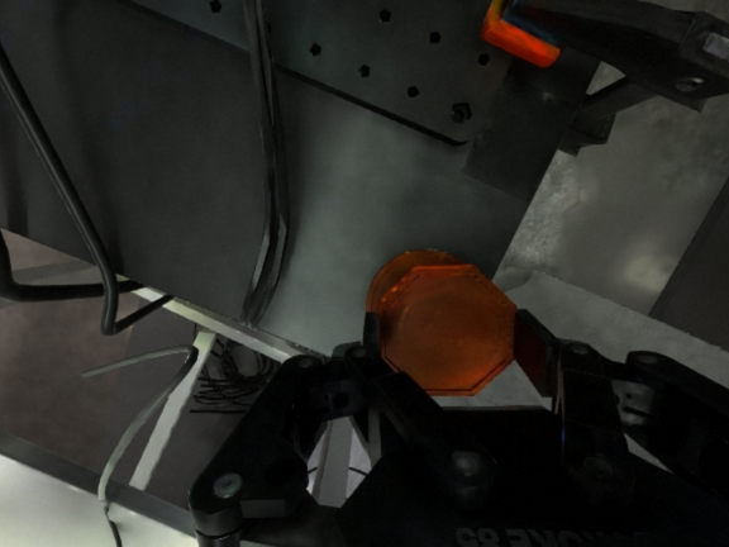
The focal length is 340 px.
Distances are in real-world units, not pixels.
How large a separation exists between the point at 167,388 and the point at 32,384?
1.479 meters

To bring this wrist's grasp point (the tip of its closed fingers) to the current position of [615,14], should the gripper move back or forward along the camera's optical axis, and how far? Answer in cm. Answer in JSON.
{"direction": "back", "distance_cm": 3.9}

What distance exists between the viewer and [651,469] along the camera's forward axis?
0.245 feet

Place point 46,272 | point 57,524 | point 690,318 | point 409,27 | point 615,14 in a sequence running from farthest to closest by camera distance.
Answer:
point 690,318
point 46,272
point 57,524
point 409,27
point 615,14

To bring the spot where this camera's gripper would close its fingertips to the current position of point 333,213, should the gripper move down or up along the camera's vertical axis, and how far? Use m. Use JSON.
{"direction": "up", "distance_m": 0.059}

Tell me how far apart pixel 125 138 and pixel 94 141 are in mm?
18

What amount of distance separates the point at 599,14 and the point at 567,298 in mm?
779

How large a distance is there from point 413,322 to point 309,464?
1.244 metres

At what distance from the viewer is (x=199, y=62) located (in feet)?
0.583

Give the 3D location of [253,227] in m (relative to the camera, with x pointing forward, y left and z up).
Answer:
(0.193, 0.063, 0.026)

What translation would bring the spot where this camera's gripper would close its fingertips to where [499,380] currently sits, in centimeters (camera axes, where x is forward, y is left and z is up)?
(78.7, -33.7, -27.3)

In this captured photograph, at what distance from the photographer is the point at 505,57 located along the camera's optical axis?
16.2 centimetres

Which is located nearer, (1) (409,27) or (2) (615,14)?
(2) (615,14)

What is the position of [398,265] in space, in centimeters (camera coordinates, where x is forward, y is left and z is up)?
(19.2, -1.9, 0.5)

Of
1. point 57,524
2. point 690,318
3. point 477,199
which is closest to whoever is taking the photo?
point 477,199

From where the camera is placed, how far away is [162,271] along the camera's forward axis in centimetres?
20.0

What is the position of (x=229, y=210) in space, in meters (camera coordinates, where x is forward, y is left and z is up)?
(0.192, 0.076, 0.035)

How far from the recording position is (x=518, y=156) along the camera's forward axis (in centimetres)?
18.2

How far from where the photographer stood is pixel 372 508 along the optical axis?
6.8 centimetres

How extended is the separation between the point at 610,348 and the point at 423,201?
58.2cm

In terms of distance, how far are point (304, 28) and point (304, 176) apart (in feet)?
0.223

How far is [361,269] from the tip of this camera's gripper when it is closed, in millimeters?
56

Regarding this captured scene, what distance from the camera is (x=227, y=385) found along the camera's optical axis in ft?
3.713

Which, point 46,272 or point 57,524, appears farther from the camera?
point 46,272

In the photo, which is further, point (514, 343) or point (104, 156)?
point (104, 156)

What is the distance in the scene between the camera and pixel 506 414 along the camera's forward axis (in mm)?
93

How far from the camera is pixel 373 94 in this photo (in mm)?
167
